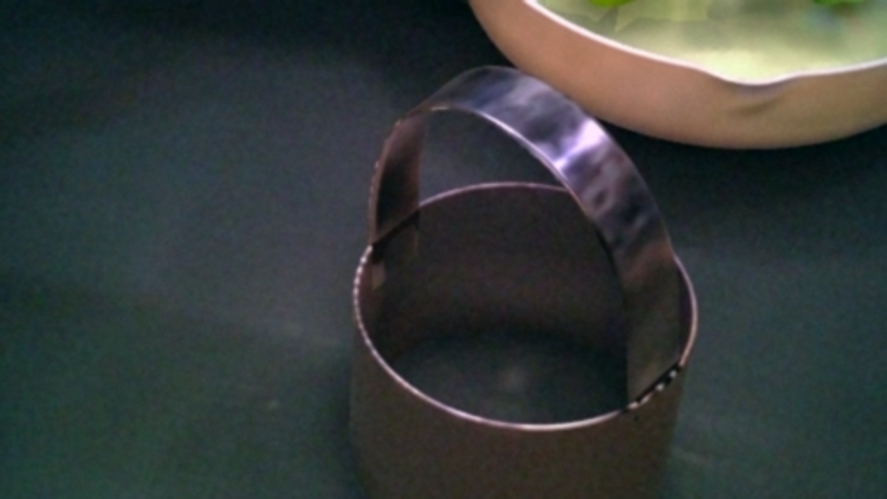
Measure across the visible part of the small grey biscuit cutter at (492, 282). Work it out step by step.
Physical size: about 5.5 cm
Edges: (353, 282), (690, 282)
Size in the image = 690 - 353 = 337 px
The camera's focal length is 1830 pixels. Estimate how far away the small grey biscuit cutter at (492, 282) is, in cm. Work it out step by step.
Distance = focal length * physical size / size in the image = 1830 * 5.5 / 337 = 29.9 cm
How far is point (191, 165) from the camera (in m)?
0.362
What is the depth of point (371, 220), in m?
0.293
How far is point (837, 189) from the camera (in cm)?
36.7
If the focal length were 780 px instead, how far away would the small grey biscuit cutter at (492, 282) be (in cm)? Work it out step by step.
Distance = focal length * physical size / size in the image = 780 * 5.5 / 337 = 12.7 cm
